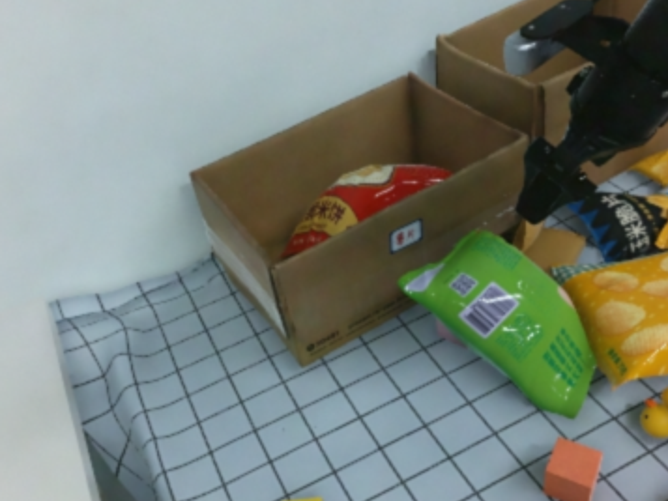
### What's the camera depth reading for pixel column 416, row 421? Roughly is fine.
Roughly 64cm.

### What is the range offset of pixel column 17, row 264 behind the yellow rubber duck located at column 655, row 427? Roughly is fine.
Roughly 16cm.

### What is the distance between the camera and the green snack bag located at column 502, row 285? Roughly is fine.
Roughly 62cm.

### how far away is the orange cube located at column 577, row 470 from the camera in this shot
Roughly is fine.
Roughly 54cm.

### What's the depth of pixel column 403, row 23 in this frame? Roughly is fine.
Roughly 83cm.

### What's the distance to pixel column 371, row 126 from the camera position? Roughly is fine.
Roughly 85cm.

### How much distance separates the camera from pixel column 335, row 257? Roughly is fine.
Roughly 64cm.

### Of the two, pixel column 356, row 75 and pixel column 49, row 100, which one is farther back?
Pixel column 356, row 75.

